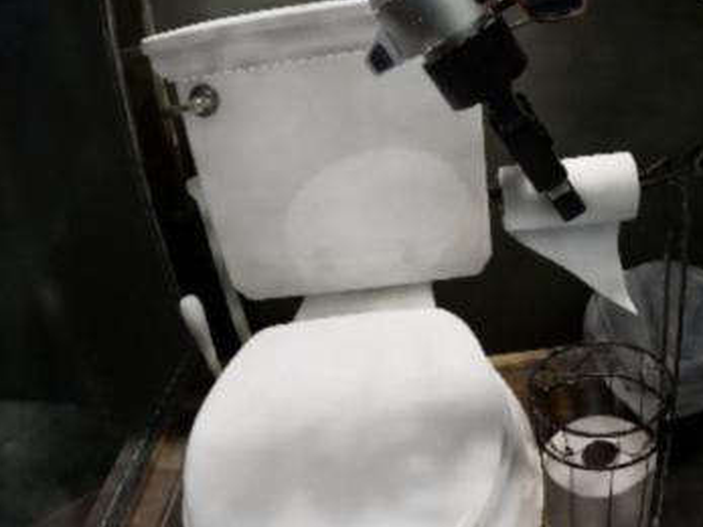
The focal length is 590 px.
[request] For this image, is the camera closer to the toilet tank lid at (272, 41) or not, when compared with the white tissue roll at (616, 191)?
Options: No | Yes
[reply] No
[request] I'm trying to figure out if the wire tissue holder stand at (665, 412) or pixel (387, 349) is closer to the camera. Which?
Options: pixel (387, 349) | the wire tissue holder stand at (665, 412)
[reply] the wire tissue holder stand at (665, 412)
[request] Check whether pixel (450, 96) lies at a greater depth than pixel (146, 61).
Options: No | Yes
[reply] No
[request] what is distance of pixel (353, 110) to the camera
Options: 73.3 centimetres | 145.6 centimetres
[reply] 73.3 centimetres
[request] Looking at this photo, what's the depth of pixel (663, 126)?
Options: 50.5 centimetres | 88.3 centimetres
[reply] 88.3 centimetres
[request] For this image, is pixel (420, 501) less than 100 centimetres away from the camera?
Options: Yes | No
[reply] Yes
